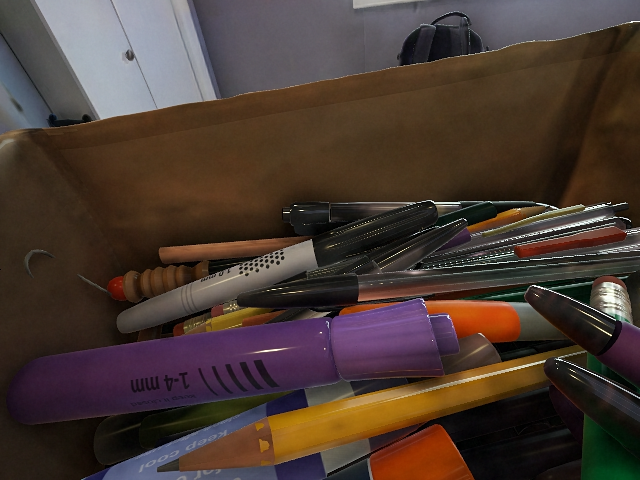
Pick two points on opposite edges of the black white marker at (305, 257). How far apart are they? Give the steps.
Physical span ~ 13.5 cm
Opposite edges: (117, 325), (437, 211)
Span in the image = sqrt((437 - 117)**2 + (325 - 211)**2) = 340 px
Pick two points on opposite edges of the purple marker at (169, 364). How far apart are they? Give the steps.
Physical span ~ 1.8 cm
Opposite edges: (166, 338), (176, 406)
Span in the image = sqrt((176 - 166)**2 + (406 - 338)**2) = 69 px
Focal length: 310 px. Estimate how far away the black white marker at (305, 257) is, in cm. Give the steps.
Depth = focal length * physical span / span in the image = 310 * 13.5 / 340 = 12.3 cm
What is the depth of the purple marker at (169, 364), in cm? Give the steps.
Depth = focal length * physical span / span in the image = 310 * 1.8 / 69 = 8.1 cm
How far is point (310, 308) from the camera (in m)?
0.09
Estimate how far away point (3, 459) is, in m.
0.08
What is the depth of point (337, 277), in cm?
8.7
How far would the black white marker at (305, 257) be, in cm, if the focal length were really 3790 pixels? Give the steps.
Depth = focal length * physical span / span in the image = 3790 * 13.5 / 340 = 150.5 cm
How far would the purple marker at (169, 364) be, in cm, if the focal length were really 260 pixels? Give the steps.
Depth = focal length * physical span / span in the image = 260 * 1.8 / 69 = 6.8 cm
